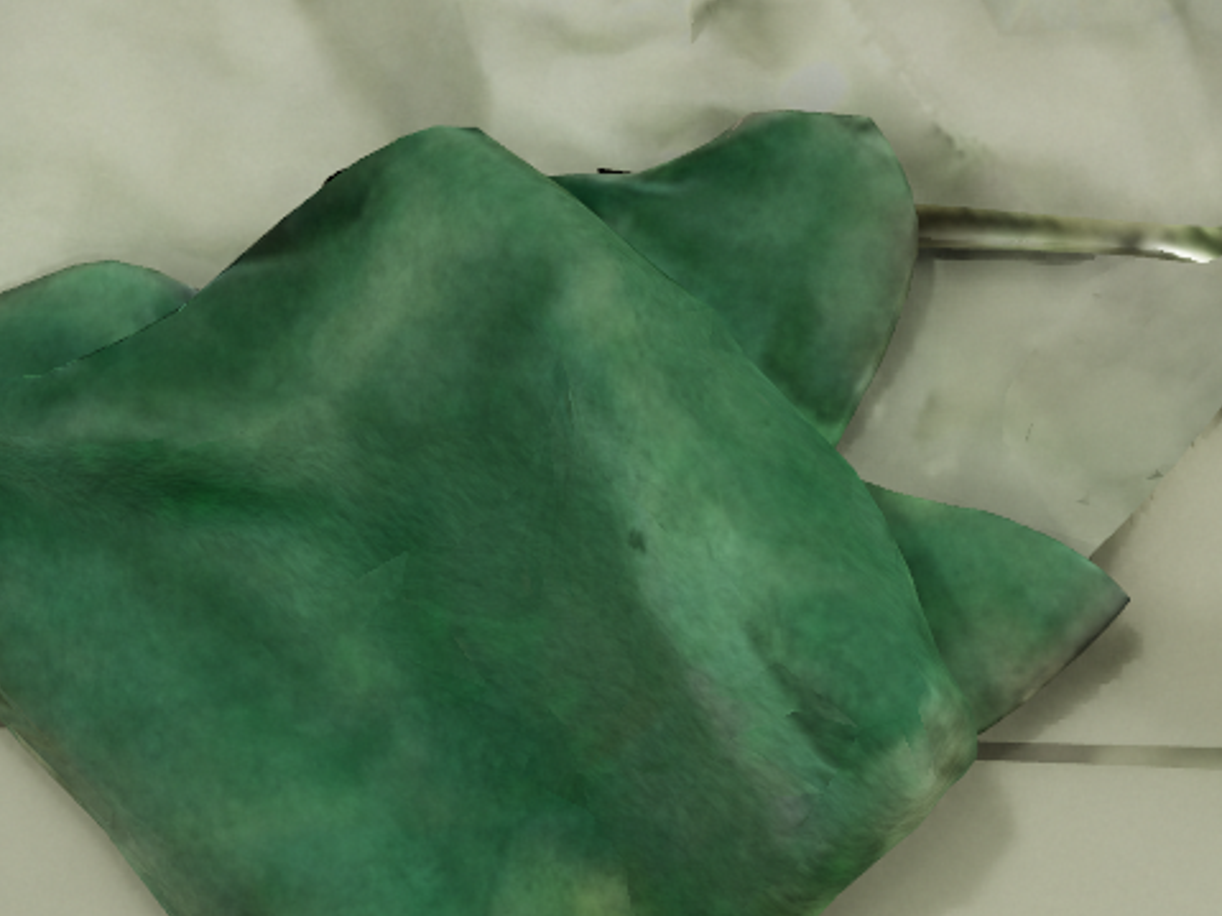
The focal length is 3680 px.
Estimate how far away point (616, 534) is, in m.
0.456
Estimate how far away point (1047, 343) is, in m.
0.506
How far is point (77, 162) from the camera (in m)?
0.525
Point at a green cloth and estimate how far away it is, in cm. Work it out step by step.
Location: (516, 669)
Opposite edges: (81, 808), (861, 398)
Size in pixels = √((861 - 81)² + (808 - 398)²) = 881 px
Actual size ≈ 11.8 cm
Distance from the camera = focal length × actual size / size in pixels = 3680 × 11.8 / 881 = 49.3 cm
